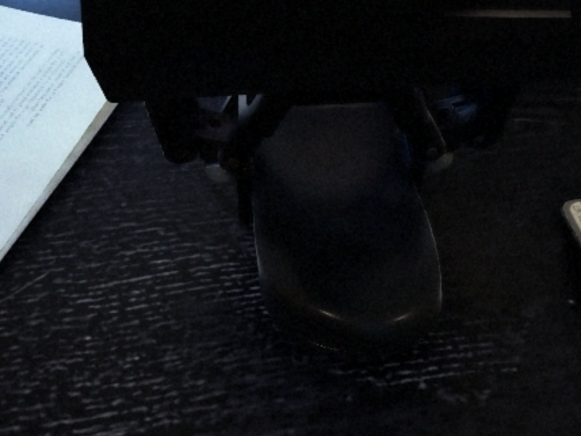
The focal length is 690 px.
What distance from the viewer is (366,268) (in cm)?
25.8

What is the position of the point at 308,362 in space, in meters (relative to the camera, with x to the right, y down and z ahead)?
(0.007, 0.059, 0.283)

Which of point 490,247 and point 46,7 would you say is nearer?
point 490,247

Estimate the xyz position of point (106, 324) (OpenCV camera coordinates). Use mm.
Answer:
(-78, 45, 294)

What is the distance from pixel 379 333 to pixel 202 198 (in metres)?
0.127

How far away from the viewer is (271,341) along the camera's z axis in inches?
11.36

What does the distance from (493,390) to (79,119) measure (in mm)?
241

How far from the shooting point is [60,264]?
313 mm

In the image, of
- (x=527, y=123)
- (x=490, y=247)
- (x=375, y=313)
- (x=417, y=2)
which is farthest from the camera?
(x=527, y=123)

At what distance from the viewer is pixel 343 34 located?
0.119m

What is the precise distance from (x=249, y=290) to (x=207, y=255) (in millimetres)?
27

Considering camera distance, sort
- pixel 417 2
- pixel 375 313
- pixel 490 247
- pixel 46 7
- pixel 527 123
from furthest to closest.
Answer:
1. pixel 46 7
2. pixel 527 123
3. pixel 490 247
4. pixel 375 313
5. pixel 417 2

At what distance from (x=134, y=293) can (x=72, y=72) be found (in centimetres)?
14.8

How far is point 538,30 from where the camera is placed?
120 millimetres

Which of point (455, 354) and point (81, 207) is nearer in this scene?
point (455, 354)

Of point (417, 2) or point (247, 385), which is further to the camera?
point (247, 385)

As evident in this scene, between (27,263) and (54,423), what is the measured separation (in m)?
0.079

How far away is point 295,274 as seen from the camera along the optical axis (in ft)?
0.843

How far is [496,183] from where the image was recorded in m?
0.342

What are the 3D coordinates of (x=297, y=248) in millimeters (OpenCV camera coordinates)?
(3, 12, 263)

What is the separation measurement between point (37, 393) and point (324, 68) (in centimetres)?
20.7

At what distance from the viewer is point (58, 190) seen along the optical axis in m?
0.340

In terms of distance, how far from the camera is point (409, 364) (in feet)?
0.924
